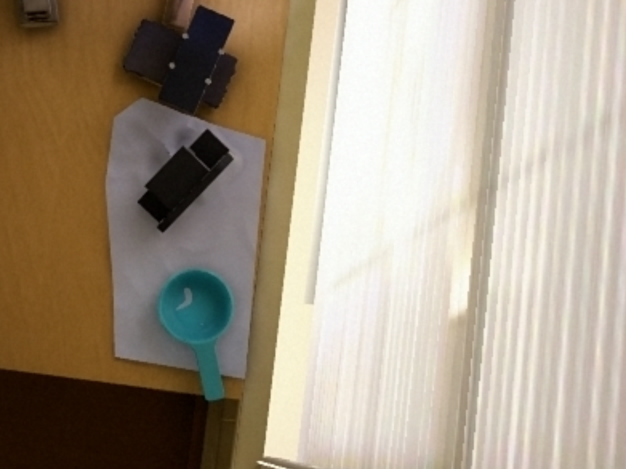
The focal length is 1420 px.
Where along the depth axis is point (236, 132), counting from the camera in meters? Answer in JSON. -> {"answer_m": 1.40}
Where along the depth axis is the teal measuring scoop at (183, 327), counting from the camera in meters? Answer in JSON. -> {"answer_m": 1.37}
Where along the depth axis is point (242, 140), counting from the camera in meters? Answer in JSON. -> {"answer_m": 1.40}
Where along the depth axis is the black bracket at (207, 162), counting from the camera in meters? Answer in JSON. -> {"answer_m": 1.36}
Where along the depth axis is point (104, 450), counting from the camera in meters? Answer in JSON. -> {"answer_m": 2.08}
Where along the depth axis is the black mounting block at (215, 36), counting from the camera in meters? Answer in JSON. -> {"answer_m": 1.35}
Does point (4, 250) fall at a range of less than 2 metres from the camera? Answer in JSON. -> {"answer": true}
